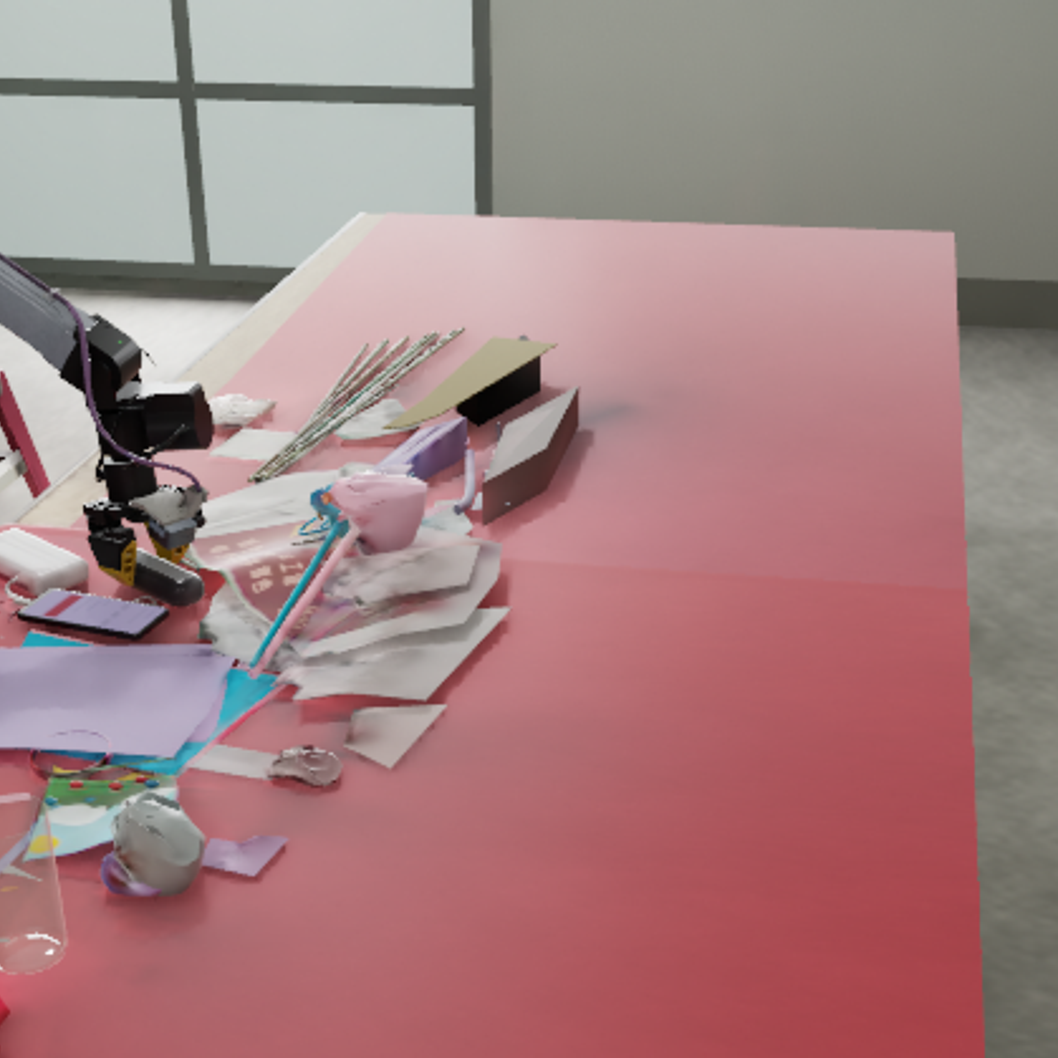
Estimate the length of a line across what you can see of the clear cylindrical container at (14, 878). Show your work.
Real span ≈ 14.6 cm
Opposite edges: (11, 974), (18, 793)
Apparent span = sqrt((18 - 11)^2 + (974 - 793)^2) = 181 px
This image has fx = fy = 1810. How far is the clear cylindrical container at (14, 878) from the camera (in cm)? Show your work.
Depth = focal length * real span / apparent span = 1810 * 14.6 / 181 = 146.0 cm
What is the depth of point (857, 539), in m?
2.218
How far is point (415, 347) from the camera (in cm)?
285.8
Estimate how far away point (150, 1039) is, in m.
1.398
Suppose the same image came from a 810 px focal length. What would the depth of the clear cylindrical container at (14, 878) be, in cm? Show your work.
Depth = focal length * real span / apparent span = 810 * 14.6 / 181 = 65.3 cm
